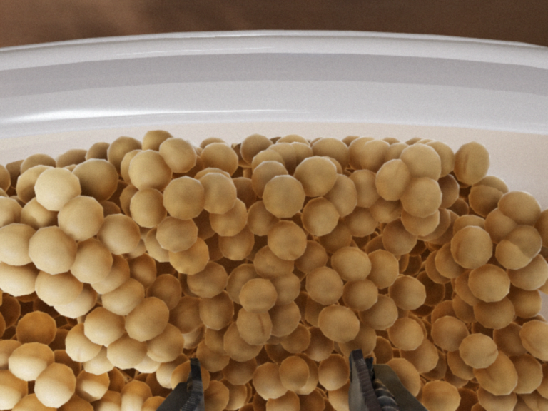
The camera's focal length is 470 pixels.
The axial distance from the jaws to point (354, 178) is 0.8 cm.
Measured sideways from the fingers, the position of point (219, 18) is 1.3 cm left.
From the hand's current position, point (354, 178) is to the right.
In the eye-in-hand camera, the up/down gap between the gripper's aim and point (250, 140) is 4.7 cm up.
